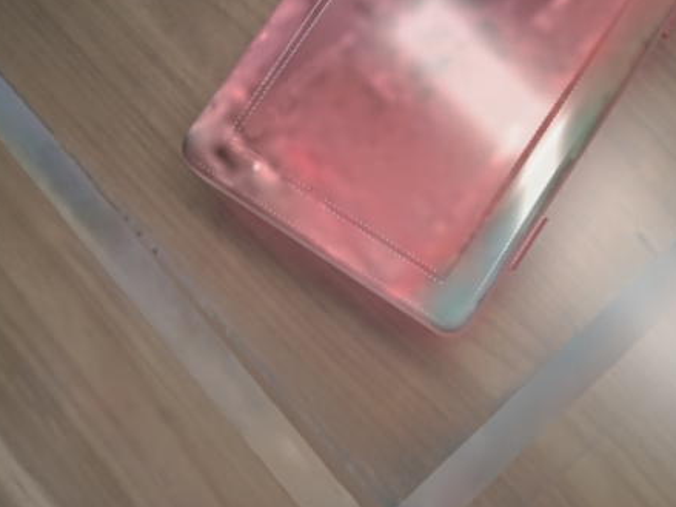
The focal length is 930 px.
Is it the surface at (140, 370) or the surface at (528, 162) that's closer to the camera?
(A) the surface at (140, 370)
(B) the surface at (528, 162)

(B) the surface at (528, 162)

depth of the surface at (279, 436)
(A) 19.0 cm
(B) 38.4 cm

(B) 38.4 cm

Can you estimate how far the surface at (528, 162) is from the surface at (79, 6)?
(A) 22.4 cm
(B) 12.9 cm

(A) 22.4 cm

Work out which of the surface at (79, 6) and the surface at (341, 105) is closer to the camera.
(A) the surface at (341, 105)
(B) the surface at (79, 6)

(A) the surface at (341, 105)

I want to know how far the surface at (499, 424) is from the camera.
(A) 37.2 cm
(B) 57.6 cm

(A) 37.2 cm

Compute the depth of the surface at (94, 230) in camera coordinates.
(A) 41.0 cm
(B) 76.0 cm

(A) 41.0 cm

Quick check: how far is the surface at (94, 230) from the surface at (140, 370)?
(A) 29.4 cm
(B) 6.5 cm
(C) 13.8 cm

(B) 6.5 cm

